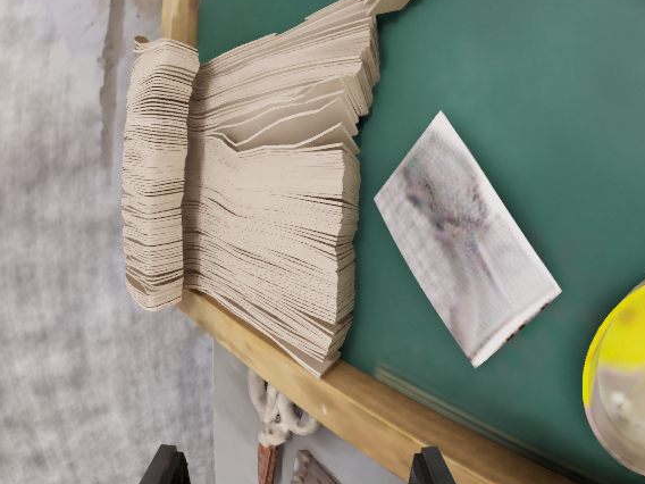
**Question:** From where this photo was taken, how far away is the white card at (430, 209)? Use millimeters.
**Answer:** 183

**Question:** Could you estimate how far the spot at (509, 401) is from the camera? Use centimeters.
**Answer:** 16.9

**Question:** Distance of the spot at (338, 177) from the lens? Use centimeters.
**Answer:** 20.5

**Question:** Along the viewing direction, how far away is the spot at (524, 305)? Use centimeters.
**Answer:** 15.8

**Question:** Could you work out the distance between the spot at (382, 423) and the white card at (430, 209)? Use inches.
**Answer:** 4.3

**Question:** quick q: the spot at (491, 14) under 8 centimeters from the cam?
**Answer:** no

